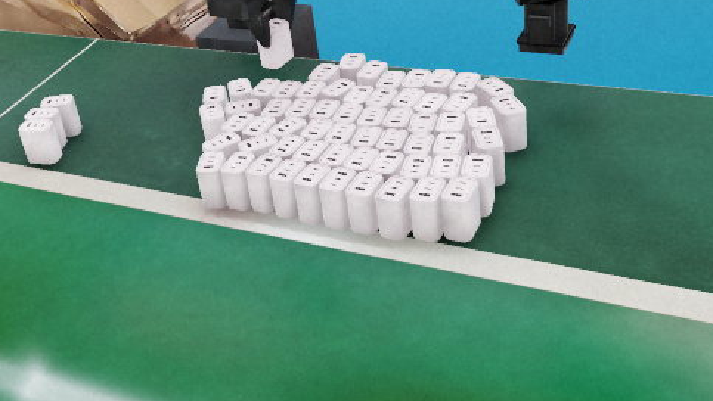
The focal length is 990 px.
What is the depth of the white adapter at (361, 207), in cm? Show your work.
True size ≈ 6.6 cm
Edges: (359, 232), (366, 171)
Size in the image = √((366 - 359)² + (232 - 171)²) = 61 px
Depth = focal length × true size / size in the image = 990 × 6.6 / 61 = 107.1 cm
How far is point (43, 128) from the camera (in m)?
1.286
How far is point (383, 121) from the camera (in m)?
1.157
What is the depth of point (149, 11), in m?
1.666
